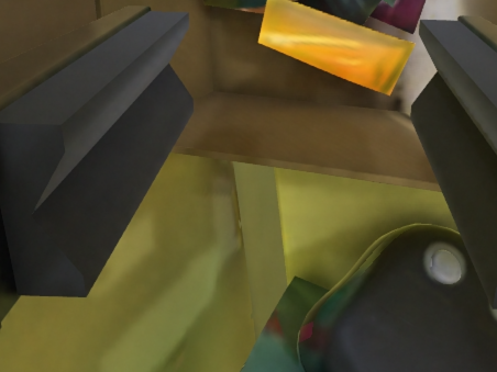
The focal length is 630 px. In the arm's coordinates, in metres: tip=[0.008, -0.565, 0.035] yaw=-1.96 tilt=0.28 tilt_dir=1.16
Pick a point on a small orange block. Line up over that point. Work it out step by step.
Small orange block: at (284, 23)
Spot straight below the gripper: (346, 33)
Gap right in the picture: about -0.016 m
Gap up in the picture: about 0.002 m
Picture right, in the arm's axes = (cos(yaw), sin(yaw)) = (cos(-1.96), sin(-1.96)) = (-0.379, -0.925)
Picture up, in the arm's axes = (-sin(yaw), cos(yaw)) = (0.925, -0.379)
Move = gap right * picture right + gap up * picture up = -0.016 * (-0.379, -0.925) + 0.002 * (0.925, -0.379) = (0.008, 0.014) m
Goal = tip + move = (0.008, -0.565) + (0.008, 0.014) = (0.016, -0.551) m
Distance to move = sqrt(0.008^2 + 0.014^2) = 0.016 m
Lined up before the move (within 0.02 m)? 0.016 < 0.02, so yes
